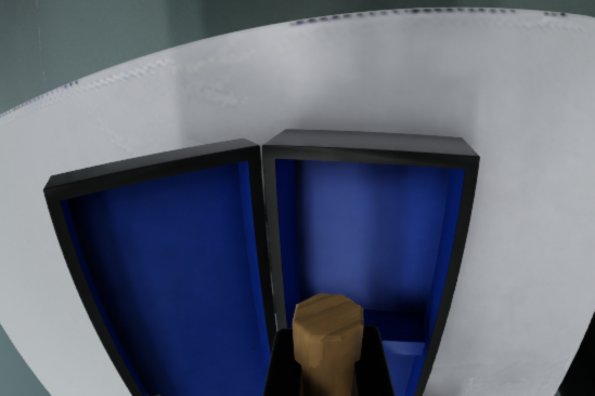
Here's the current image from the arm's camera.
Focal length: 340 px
- How long is a straight line from the fingertips to the case at <164, 214>? (Unit: centimetres) A rough figure will do. Format: JSON
- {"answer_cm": 6}
